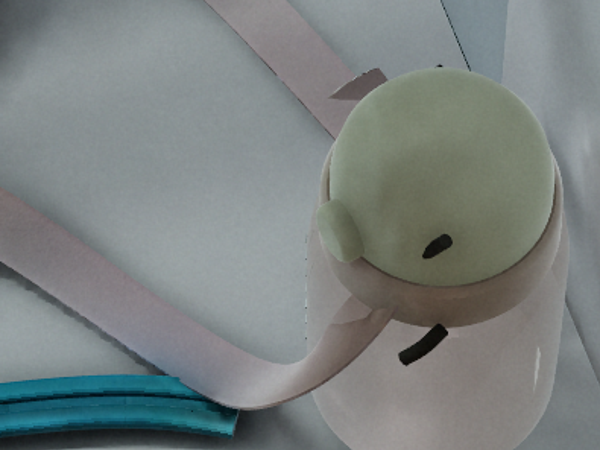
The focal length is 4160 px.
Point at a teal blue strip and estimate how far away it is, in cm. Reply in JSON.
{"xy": [25, 397], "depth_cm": 154.8}
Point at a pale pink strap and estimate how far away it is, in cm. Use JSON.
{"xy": [70, 277], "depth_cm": 157.6}
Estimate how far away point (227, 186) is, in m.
1.607
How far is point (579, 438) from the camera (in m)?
1.565
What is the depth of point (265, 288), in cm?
158.7
